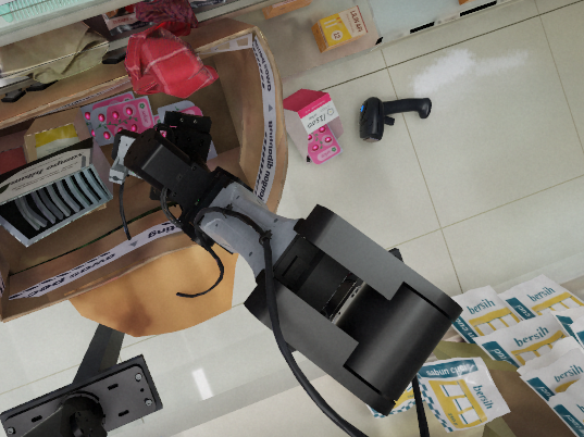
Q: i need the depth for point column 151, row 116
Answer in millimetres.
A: 924 mm.
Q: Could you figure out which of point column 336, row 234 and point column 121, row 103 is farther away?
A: Point column 121, row 103.
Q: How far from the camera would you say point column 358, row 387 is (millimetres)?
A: 352 mm.
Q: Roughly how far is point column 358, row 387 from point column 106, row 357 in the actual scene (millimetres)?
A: 610 mm.
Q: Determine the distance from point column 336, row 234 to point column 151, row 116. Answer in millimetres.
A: 679 mm.
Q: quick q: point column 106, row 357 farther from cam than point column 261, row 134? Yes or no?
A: Yes.
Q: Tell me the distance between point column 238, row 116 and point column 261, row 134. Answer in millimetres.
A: 205 mm.
